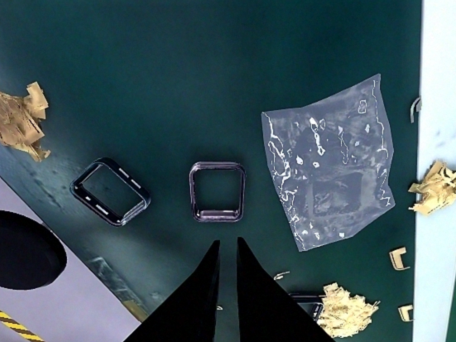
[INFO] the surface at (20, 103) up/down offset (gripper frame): up 7.3 centimetres
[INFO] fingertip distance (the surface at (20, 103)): 16.0 centimetres
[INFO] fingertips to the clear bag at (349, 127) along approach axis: 5.6 centimetres
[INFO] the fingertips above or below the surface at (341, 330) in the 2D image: above
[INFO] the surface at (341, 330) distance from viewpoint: 22.7 centimetres
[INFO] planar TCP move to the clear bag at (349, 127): right 8.4 centimetres, up 5.7 centimetres
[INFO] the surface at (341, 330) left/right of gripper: right
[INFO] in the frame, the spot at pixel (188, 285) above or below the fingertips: below
